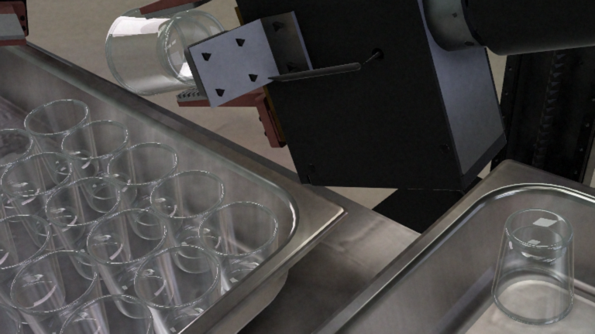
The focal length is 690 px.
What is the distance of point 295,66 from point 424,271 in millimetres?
182

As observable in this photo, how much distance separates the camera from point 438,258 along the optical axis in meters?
0.425

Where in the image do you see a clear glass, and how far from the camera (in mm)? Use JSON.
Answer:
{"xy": [548, 260], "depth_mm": 411}

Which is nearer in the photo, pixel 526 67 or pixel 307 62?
pixel 307 62

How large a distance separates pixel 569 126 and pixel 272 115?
75.1 cm

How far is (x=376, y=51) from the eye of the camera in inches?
12.52

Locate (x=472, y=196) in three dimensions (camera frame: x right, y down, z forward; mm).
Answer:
(115, 20, 455)

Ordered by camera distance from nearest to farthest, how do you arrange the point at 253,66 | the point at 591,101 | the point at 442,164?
the point at 442,164 → the point at 253,66 → the point at 591,101

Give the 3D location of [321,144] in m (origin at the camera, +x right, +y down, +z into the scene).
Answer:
(0.011, -0.010, 0.309)

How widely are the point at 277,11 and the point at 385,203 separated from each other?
1.029 meters

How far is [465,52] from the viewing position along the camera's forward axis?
27.2 cm

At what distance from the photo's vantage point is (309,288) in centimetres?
48.1

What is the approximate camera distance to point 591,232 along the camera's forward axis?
445mm

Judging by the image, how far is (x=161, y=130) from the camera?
1.754 ft

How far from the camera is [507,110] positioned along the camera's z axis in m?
0.984

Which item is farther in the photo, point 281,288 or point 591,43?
point 281,288

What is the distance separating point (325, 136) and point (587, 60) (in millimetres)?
707

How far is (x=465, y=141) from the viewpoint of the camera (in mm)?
273
